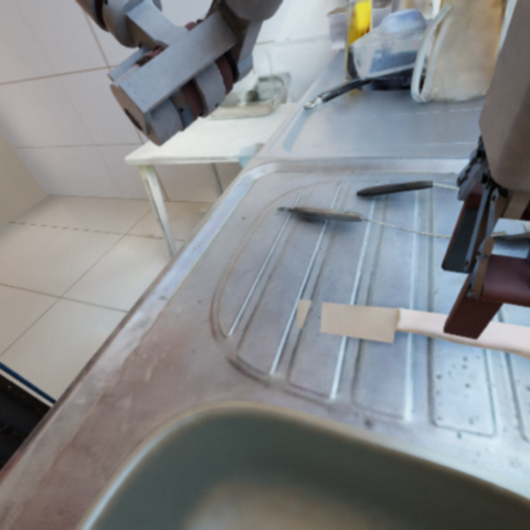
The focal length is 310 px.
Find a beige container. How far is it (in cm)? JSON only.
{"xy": [455, 25], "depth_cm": 57.6}
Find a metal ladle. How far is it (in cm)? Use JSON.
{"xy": [317, 212], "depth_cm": 39.7}
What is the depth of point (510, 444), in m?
0.20
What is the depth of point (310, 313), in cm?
30.3
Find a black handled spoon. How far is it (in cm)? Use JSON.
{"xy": [364, 192], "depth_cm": 42.3}
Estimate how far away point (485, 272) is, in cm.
15.3
